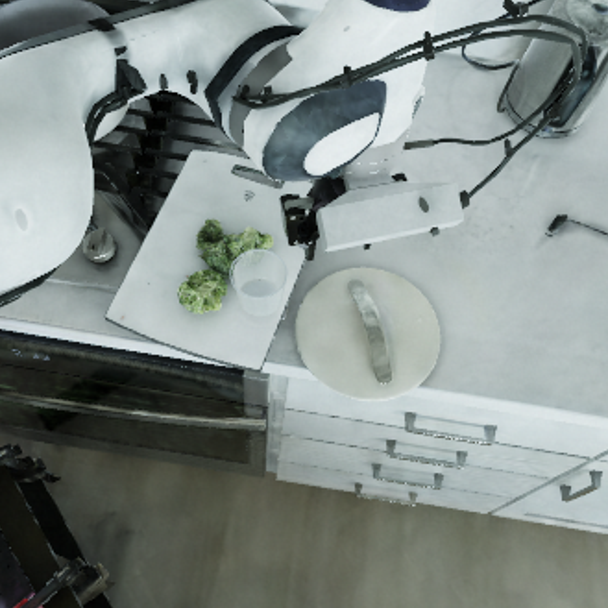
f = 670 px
Query: Guess how far point (494, 309) is from the lens. Answer in cm. Answer in JSON.
Result: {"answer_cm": 96}
Query: At what distance from the camera does the round pot lid at pixel (364, 350) appear (cm)? Answer in JSON.
Result: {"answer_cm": 90}
Query: i need the depth for the drawer at pixel (344, 483)
Answer in cm. Answer in JSON.
Result: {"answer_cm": 156}
Query: what is distance of the clear plastic cup at pixel (261, 300) to the camera
Answer in cm. Answer in JSON.
Result: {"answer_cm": 81}
